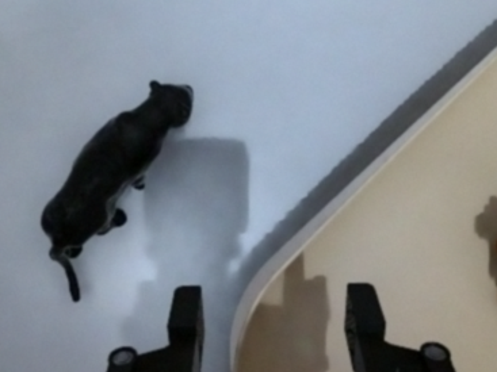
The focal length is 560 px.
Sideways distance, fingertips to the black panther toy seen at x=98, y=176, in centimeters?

Left by 6.7 centimeters

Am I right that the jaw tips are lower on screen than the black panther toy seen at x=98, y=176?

Yes

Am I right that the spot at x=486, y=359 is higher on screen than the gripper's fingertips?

No

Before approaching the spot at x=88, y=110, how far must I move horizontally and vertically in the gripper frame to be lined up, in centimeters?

Left by 8.7 centimeters and up by 1.8 centimeters

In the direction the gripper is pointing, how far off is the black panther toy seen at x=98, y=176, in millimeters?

65 millimeters

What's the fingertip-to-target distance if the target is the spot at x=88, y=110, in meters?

0.158 meters

